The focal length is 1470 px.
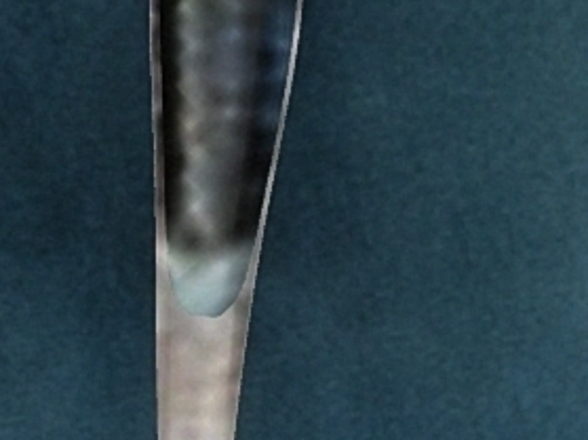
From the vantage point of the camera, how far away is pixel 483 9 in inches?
9.31

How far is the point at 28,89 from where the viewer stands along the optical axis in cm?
23.5

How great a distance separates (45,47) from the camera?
0.23 metres

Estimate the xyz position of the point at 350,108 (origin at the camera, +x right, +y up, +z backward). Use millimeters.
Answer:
(9, 18, -240)

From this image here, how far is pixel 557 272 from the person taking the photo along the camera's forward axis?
253 millimetres

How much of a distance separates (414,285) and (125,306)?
0.05 m

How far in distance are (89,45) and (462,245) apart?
71mm

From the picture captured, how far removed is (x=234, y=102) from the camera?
0.571 feet

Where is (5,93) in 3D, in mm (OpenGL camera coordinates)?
(-47, 21, -235)

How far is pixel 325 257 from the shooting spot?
249 millimetres

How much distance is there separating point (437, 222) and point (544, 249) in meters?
0.02

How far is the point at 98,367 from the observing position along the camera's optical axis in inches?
9.96

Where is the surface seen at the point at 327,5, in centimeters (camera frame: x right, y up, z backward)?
(0.5, 3.4, -23.4)

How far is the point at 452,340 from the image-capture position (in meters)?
0.26

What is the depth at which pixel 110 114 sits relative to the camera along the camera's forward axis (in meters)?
0.24

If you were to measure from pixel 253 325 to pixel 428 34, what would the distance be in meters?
0.06
